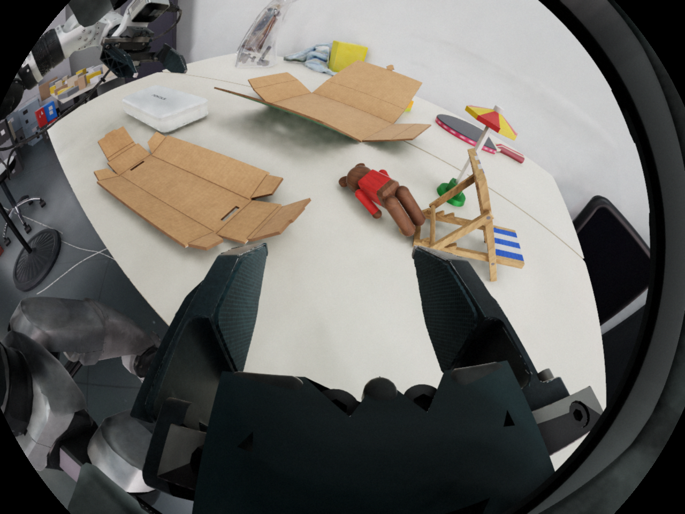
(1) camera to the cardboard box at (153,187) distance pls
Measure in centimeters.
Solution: 20.9 cm.
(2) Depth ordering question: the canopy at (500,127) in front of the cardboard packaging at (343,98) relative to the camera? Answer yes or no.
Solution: Yes.
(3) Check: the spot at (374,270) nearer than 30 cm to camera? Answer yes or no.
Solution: Yes.
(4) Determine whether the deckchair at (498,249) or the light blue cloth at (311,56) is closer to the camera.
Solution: The deckchair.
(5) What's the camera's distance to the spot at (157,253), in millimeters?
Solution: 171 mm.
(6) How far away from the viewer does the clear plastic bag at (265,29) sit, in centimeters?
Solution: 48.6 cm.
